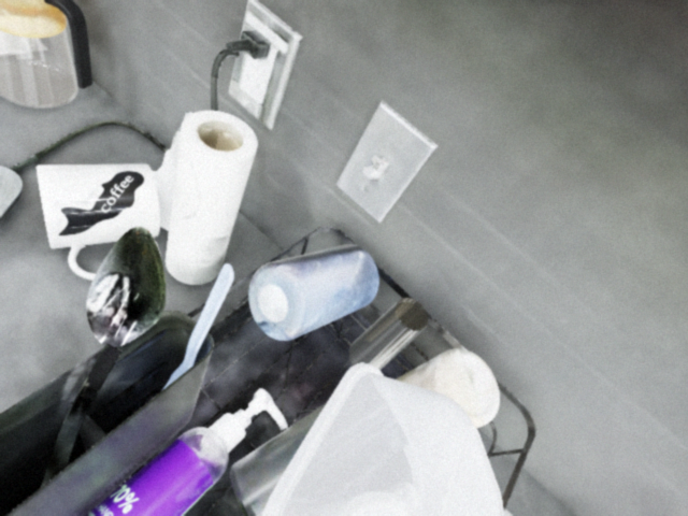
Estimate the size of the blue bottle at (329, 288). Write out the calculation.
Actual size ≈ 13.7 cm
Edge pixels: (250, 308), (378, 276)
Size in pixels = √((378 − 250)² + (308 − 276)²) = 132 px
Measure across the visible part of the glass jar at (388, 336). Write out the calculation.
Actual size ≈ 3.9 cm
Edge pixels: (375, 322), (401, 350)
Size in pixels = √((401 − 375)² + (350 − 322)²) = 38 px
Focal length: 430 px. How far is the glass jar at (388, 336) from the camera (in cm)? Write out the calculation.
Depth = focal length × actual size ÷ size in pixels = 430 × 3.9 ÷ 38 = 44.1 cm
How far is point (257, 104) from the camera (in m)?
0.470
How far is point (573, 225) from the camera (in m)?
0.350
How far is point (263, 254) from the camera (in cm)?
57.5
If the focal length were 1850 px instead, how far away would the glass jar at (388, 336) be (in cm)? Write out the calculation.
Depth = focal length × actual size ÷ size in pixels = 1850 × 3.9 ÷ 38 = 189.9 cm
